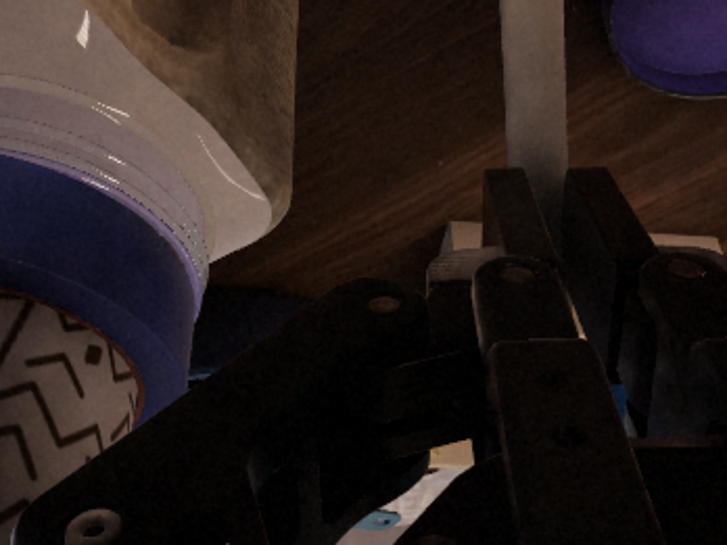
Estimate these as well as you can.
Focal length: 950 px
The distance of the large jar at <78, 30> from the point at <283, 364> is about 11.6cm.
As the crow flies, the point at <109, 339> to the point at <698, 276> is 11.6cm.
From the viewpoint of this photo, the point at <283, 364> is 11.0cm away.
